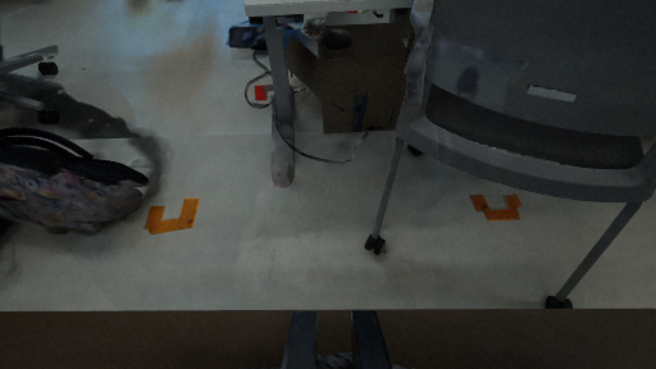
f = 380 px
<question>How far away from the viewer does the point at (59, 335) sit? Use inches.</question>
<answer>The point at (59, 335) sits about 6.4 inches away.</answer>
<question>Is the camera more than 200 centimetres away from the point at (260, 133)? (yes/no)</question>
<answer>no</answer>
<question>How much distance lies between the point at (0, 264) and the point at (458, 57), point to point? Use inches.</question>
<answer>About 53.9 inches.</answer>
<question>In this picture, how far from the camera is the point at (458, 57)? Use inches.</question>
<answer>Somewhere near 27.1 inches.</answer>
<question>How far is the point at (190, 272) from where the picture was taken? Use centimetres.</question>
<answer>Its depth is about 109.9 centimetres.</answer>
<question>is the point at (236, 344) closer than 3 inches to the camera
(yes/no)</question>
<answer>no</answer>
